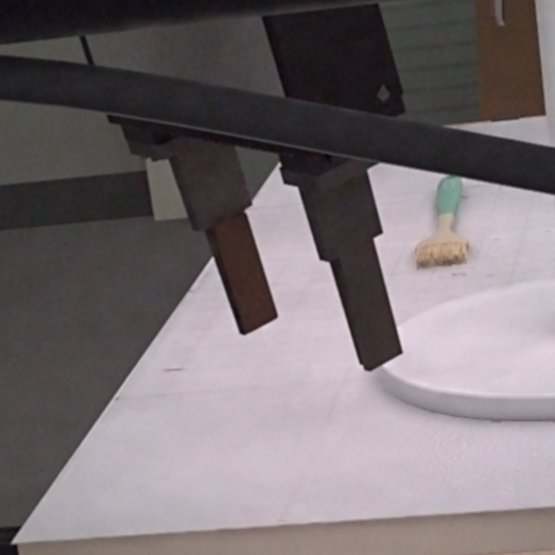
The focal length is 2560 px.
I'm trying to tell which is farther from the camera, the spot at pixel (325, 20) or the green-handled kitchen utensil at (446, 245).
green-handled kitchen utensil at (446, 245)
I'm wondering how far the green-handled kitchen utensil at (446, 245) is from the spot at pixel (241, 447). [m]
0.320
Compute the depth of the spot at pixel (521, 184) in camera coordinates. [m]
0.353
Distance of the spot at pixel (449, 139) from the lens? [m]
0.353
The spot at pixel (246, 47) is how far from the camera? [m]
0.883
